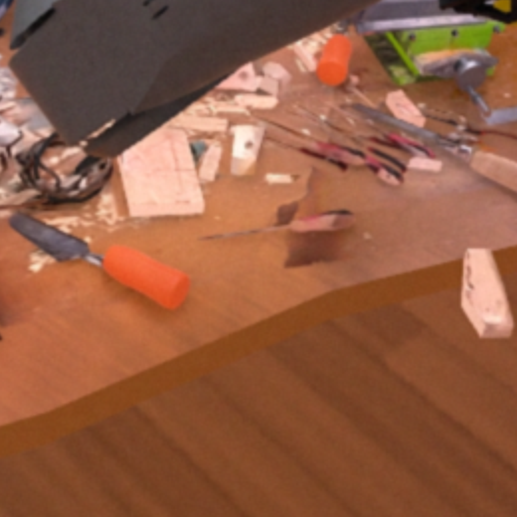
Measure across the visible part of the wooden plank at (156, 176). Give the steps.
True size ≈ 7.3 cm
Edges: (123, 184), (194, 168)
Size in the image = √((194 - 123)² + (184 - 168)²) = 73 px
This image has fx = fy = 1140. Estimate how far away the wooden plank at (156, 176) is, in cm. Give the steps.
Depth = focal length × true size / size in the image = 1140 × 7.3 / 73 = 114.0 cm
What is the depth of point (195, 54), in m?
0.502
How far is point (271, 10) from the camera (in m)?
0.471
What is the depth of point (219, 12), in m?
0.477
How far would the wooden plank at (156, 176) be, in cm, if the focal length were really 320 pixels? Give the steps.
Depth = focal length × true size / size in the image = 320 × 7.3 / 73 = 32.0 cm
